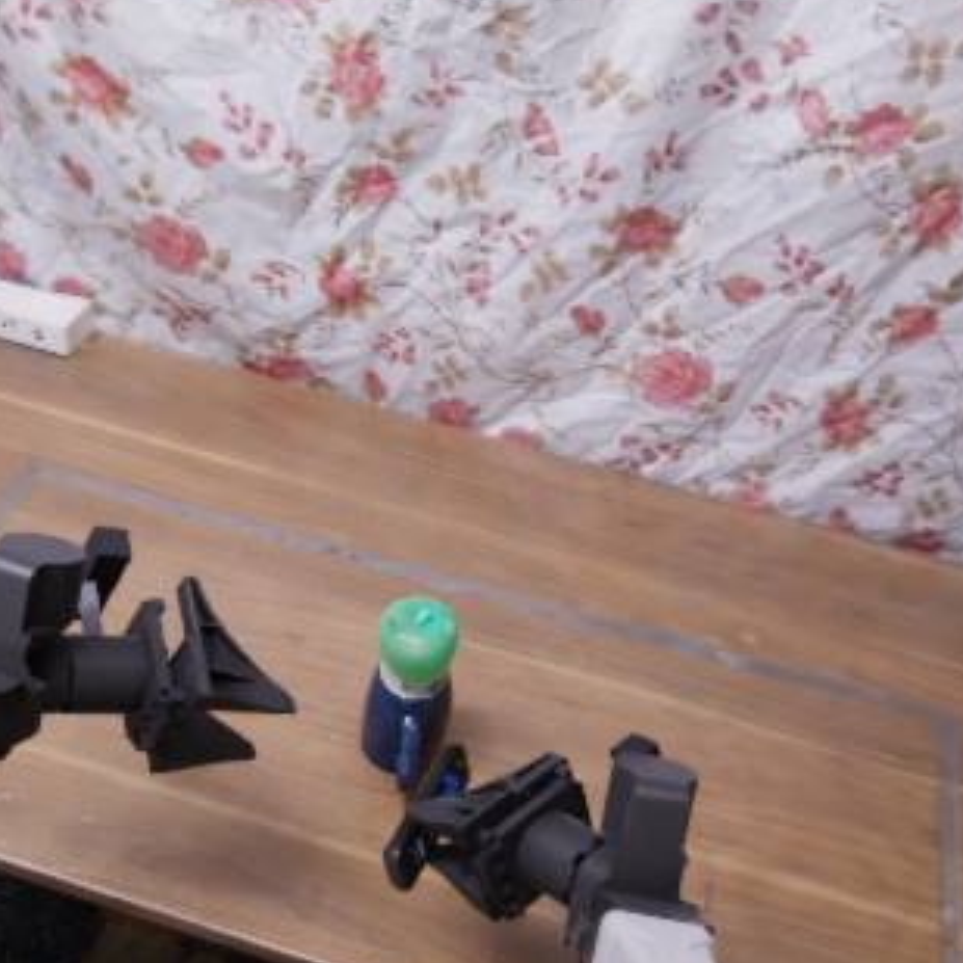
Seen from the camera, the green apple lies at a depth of 1.0 metres.
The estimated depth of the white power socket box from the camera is 1.5 metres.
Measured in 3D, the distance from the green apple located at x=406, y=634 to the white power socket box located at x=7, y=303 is 0.8 metres.
